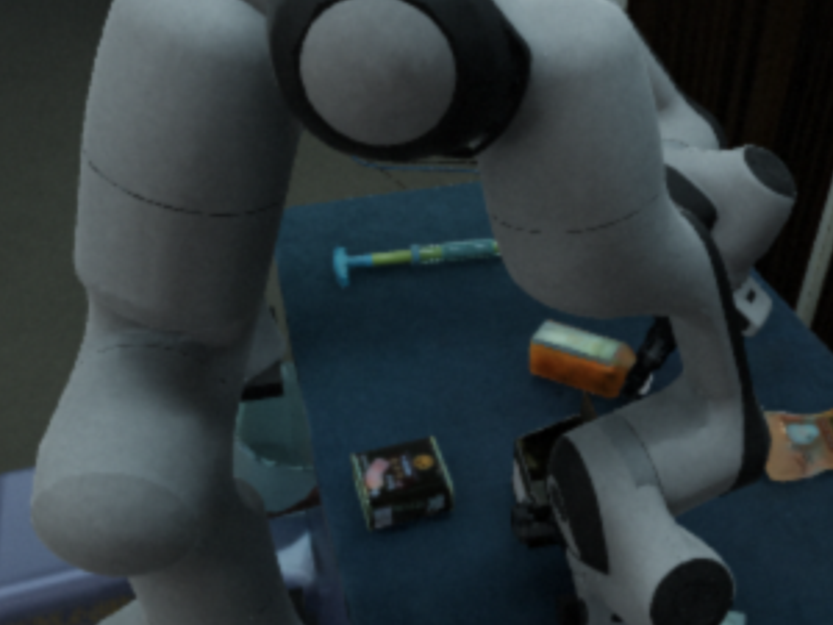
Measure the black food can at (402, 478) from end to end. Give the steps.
True span: about 9.1 cm
Edges: (394, 444), (413, 521)
Span in the image = sqrt((413 - 394)^2 + (521 - 444)^2) = 79 px
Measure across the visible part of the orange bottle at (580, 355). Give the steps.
True span: about 7.1 cm
Edges: (571, 385), (588, 333)
Span in the image = sqrt((588 - 571)^2 + (385 - 333)^2) = 55 px
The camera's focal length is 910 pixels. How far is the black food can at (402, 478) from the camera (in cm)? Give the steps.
Distance = focal length * true span / span in the image = 910 * 9.1 / 79 = 104.8 cm
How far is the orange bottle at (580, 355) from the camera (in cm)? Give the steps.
Distance = focal length * true span / span in the image = 910 * 7.1 / 55 = 117.5 cm
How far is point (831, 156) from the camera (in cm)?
202.3
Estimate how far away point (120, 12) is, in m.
0.44
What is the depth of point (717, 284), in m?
0.61
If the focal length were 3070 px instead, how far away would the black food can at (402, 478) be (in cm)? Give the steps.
Distance = focal length * true span / span in the image = 3070 * 9.1 / 79 = 353.6 cm
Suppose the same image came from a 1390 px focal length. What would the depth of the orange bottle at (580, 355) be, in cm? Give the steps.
Distance = focal length * true span / span in the image = 1390 * 7.1 / 55 = 179.4 cm
